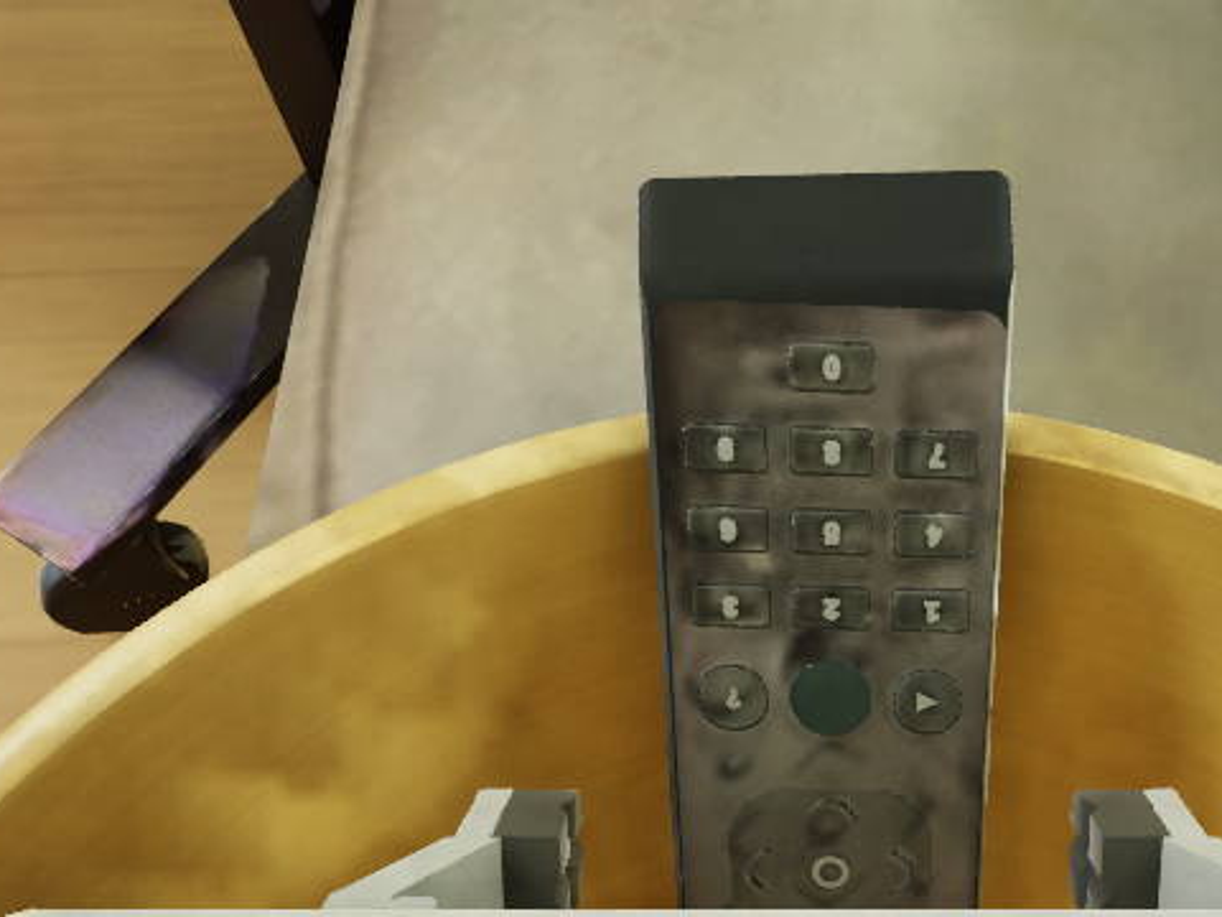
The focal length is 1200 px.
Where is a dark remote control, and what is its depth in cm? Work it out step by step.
Location: (818, 699)
Opposite edges: (654, 546), (999, 538)
Size in the image = √((999 − 654)² + (546 − 538)²) = 345 px
Real size ≈ 4.6 cm
Distance from the camera = focal length × real size ÷ size in the image = 1200 × 4.6 ÷ 345 = 16.0 cm
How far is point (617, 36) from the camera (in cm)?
37.2
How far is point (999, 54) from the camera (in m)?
0.37
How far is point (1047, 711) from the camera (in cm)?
21.1
